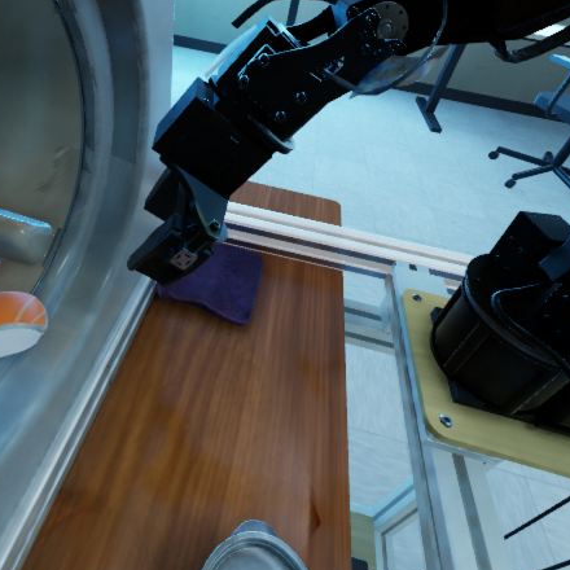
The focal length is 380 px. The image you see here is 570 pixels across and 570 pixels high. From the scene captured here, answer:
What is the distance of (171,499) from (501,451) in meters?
0.233

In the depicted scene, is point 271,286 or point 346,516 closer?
point 346,516

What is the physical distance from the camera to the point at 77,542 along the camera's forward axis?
0.266 m

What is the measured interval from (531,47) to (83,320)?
30.3 cm

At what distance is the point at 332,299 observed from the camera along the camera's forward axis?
453 mm

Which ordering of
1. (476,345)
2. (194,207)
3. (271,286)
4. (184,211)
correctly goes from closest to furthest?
(194,207) → (184,211) → (476,345) → (271,286)

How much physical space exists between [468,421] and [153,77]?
34.3 centimetres

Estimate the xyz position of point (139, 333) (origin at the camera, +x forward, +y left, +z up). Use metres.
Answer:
(0.365, 0.143, -0.041)

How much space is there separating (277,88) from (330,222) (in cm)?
40.2

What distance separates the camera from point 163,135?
0.165m

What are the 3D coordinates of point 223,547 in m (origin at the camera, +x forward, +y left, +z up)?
(0.241, 0.038, -0.136)

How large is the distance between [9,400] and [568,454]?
376 mm

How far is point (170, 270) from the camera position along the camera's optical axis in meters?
0.212

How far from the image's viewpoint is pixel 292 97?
0.155m

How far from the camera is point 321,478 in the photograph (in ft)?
1.094

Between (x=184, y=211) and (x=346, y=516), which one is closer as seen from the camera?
(x=184, y=211)

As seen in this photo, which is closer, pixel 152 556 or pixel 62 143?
pixel 62 143

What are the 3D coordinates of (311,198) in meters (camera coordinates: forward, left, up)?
(0.577, -0.035, 0.140)

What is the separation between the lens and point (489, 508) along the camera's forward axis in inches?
12.37

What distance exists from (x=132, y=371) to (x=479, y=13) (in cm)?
34.2

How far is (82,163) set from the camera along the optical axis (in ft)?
0.830

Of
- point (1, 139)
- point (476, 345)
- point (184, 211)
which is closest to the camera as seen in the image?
point (184, 211)

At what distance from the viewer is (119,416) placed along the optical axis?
317 millimetres
